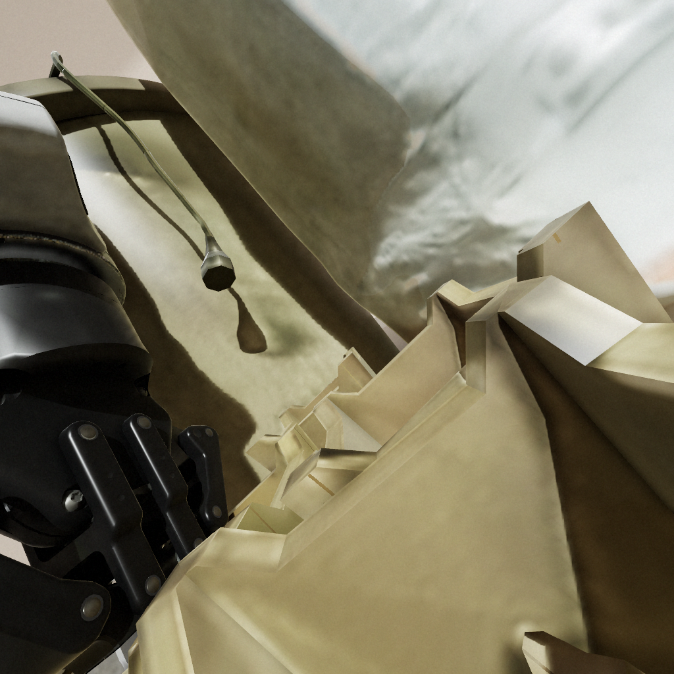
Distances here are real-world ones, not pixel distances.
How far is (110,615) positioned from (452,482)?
10.9 centimetres

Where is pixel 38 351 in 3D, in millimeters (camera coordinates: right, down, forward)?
(-103, 5, 101)

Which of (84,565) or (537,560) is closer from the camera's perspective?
(537,560)

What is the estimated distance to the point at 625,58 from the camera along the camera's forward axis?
4.01 inches

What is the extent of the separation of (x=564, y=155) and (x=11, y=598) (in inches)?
8.56

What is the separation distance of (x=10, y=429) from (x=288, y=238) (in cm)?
31.9

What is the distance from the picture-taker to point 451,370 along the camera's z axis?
0.140 meters

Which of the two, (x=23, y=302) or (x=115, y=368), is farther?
(x=115, y=368)

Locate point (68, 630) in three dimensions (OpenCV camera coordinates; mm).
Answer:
(-67, 74, 73)

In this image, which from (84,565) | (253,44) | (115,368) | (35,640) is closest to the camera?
(35,640)

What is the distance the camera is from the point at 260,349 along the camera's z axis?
283 mm

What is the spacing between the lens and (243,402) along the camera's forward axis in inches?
10.63

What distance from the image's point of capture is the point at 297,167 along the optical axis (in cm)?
21.1

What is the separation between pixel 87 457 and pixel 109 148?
0.302 m

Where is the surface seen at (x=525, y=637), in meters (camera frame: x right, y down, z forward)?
(0.044, 0.070, 0.068)

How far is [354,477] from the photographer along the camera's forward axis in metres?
0.063

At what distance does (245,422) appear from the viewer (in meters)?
0.269

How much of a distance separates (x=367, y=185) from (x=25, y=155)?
157 mm

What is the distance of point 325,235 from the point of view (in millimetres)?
252

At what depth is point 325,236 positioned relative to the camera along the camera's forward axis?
253 millimetres

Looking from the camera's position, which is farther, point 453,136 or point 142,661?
point 453,136

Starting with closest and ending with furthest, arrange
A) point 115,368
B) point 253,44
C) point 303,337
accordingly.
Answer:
point 115,368 → point 253,44 → point 303,337

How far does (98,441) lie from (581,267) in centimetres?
15.7
